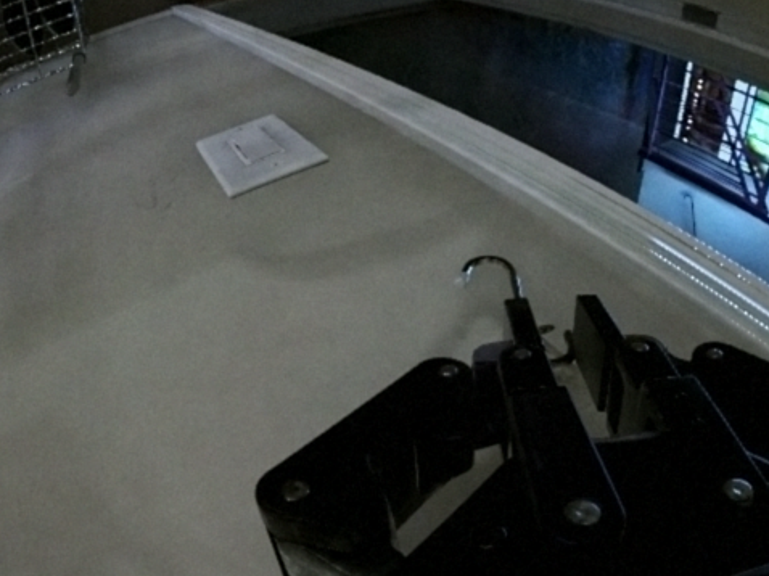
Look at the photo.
how far in front of the tool tip is the light switch located at (306, 156), along the approach
In centimetres, please. Number only.
21.4
how much left or right till im lined up with the light switch located at (306, 156)
In centimetres, please.
13.7 left
